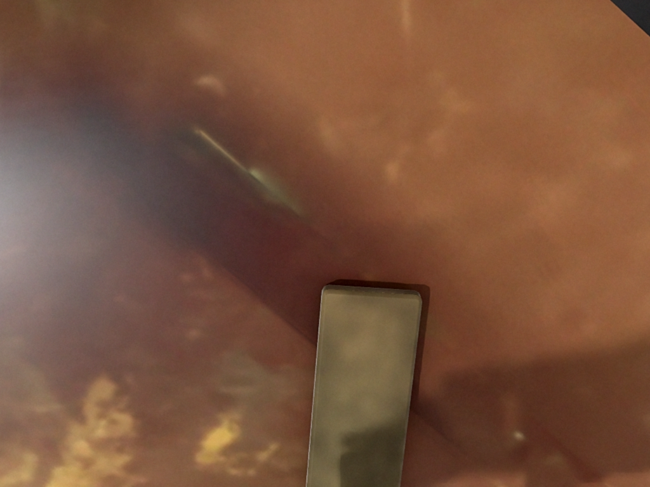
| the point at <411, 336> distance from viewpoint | 18 centimetres. |
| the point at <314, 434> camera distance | 19 centimetres. |
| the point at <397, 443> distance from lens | 19 centimetres. |
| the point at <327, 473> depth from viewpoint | 19 centimetres. |
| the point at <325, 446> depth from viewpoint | 19 centimetres. |
